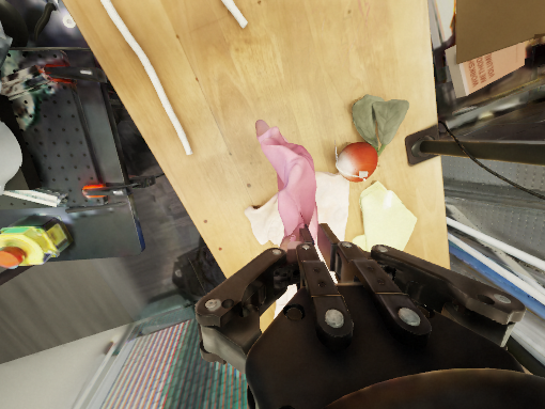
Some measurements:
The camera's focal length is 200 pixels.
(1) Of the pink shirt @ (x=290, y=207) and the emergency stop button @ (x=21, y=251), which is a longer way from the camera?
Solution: the emergency stop button
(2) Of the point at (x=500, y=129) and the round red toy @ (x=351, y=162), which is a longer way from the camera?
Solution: the point at (x=500, y=129)
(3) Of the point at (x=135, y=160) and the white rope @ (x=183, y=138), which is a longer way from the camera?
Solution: the point at (x=135, y=160)
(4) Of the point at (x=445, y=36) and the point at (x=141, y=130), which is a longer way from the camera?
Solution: the point at (x=445, y=36)
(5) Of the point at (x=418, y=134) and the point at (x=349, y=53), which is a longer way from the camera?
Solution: the point at (x=418, y=134)
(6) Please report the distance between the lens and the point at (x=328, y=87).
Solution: ~40.2cm
